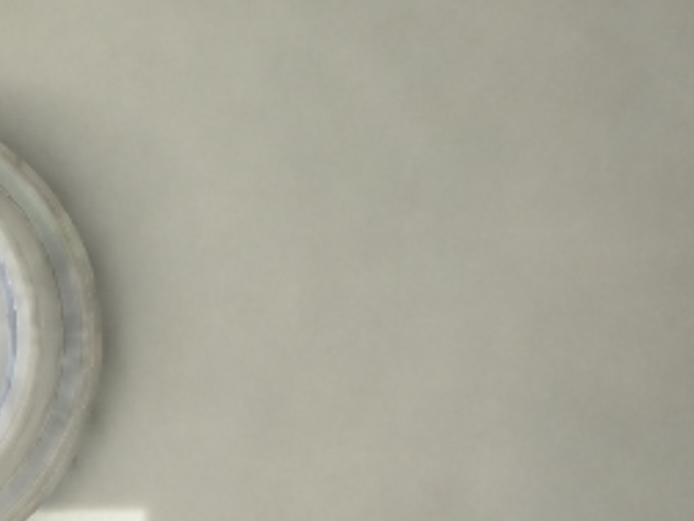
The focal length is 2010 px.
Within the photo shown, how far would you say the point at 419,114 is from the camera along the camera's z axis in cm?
37.9

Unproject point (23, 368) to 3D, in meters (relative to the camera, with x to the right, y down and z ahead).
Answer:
(-0.057, 0.019, 0.355)

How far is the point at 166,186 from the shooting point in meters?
0.378

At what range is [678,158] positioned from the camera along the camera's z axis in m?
0.378

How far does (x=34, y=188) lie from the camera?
37.0 centimetres

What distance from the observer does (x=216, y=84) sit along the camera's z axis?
38.0cm

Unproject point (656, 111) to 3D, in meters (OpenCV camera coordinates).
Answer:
(0.057, -0.028, 0.379)

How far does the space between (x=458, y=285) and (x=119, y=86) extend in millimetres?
74

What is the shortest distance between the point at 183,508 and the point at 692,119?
11.8cm

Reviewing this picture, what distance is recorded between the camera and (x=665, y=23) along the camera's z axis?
0.381m

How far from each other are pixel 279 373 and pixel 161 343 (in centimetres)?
2.3

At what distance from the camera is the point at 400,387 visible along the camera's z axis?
373 millimetres

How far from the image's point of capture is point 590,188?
0.377m

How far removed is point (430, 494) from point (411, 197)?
0.055m

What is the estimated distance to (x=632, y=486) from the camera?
371 mm

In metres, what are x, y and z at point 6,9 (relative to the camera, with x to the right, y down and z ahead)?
(-0.065, -0.048, 0.382)
